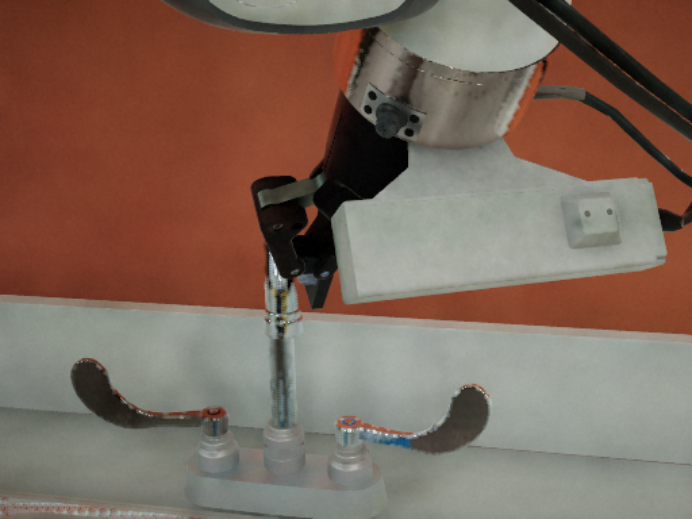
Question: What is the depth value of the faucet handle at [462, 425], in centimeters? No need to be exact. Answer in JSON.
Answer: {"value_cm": 62}

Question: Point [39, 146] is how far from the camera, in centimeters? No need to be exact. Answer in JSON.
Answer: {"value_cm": 76}

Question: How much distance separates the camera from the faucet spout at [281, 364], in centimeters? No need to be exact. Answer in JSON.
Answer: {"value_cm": 65}

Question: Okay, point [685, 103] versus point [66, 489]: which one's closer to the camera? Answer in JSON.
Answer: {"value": "point [685, 103]"}

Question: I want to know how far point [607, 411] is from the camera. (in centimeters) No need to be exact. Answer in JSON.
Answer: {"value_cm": 72}

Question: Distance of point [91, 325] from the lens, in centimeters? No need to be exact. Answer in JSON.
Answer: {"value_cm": 79}

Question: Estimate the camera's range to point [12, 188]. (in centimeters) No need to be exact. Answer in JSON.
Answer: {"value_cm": 78}

